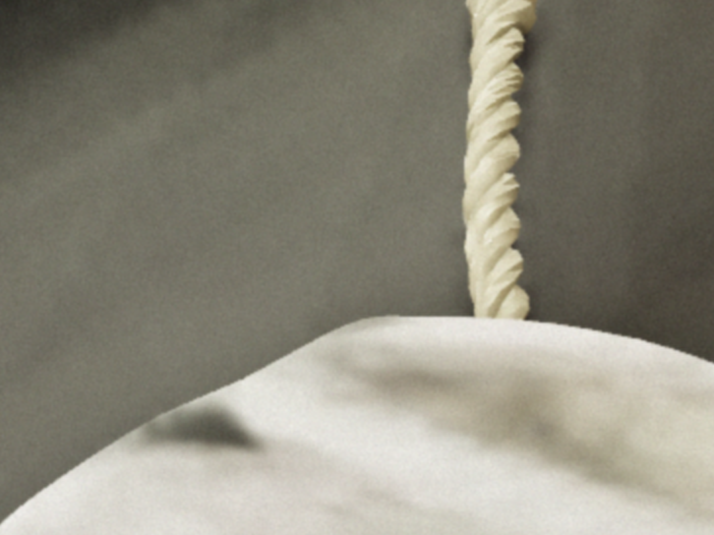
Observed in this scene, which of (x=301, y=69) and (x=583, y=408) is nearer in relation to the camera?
(x=583, y=408)

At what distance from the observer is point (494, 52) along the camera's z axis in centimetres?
59.8

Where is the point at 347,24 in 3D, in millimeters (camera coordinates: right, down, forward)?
(-2, -56, 625)

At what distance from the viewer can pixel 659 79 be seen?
609mm

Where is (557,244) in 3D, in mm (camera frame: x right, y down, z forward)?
(42, -5, 573)

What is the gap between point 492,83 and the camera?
592 mm

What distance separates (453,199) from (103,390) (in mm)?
89

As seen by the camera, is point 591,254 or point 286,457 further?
point 591,254

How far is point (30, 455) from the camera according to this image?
1.758 ft

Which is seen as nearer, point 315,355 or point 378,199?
point 315,355

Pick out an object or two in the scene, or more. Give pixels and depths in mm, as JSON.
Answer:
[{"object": "cord", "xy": [508, 20], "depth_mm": 606}]

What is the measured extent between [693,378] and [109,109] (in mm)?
168

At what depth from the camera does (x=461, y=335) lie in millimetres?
511

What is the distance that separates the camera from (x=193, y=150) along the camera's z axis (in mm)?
596

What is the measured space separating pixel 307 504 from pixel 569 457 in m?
0.049

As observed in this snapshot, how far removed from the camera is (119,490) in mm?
473

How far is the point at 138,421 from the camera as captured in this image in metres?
0.541
